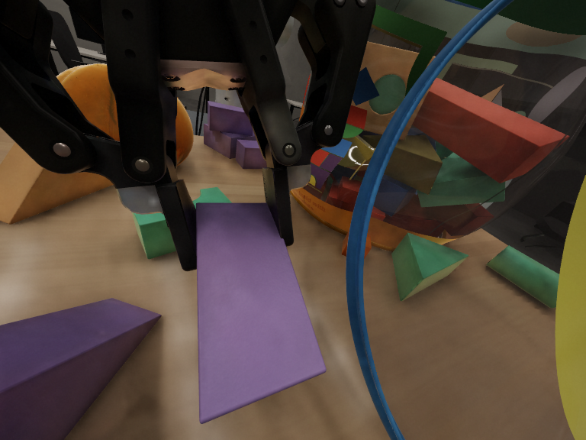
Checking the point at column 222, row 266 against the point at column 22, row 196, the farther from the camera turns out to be the point at column 22, row 196.
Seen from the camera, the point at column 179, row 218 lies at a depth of 76mm.
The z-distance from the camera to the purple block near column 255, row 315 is 68mm.
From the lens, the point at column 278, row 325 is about 68mm away.
